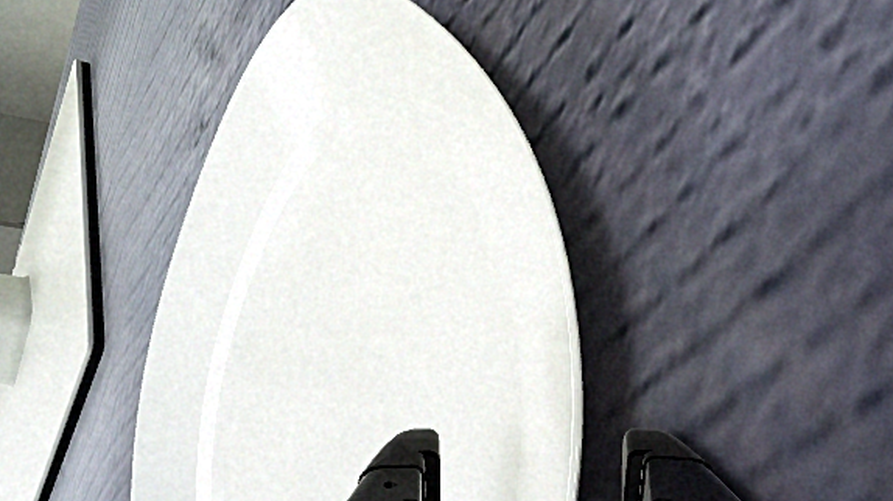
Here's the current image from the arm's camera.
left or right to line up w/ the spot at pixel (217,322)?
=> left
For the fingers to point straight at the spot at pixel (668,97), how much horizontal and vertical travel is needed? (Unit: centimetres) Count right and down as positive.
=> [2.2, -3.8]
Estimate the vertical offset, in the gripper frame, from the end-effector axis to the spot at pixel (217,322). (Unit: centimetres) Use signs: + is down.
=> 7.0
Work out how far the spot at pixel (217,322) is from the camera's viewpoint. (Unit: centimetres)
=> 30.7
